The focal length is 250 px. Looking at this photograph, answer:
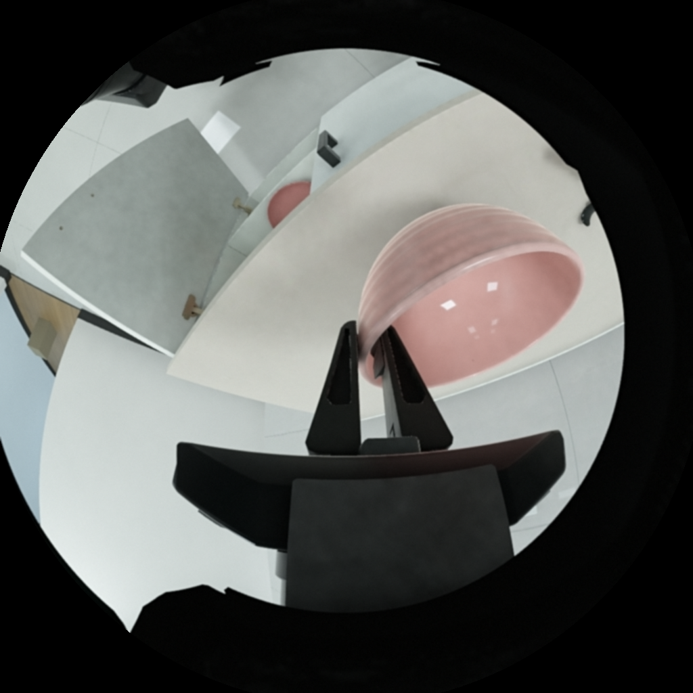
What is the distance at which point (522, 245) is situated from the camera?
2.46 inches

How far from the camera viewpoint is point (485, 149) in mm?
114

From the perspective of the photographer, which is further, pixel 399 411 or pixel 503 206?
pixel 503 206

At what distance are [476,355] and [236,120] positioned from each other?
99.5cm

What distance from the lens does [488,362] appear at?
0.578ft

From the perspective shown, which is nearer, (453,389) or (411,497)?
(411,497)

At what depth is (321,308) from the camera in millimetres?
270

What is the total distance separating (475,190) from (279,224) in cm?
16.1

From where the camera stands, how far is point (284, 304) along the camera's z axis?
0.260 m

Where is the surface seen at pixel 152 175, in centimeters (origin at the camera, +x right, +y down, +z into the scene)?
(-43.8, -38.6, 33.9)

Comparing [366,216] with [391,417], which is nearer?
[391,417]

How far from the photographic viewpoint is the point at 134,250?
1.033 ft

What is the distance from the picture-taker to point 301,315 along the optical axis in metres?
0.279

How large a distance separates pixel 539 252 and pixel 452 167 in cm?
8.4

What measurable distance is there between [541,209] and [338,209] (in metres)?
0.182

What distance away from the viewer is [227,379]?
438 mm

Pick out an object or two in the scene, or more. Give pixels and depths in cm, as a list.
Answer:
- pink bowl (470,277): 17.1 cm
- cabinet door (169,223): 39.9 cm

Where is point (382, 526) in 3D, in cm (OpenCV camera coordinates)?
(0.6, 3.1, 3.5)
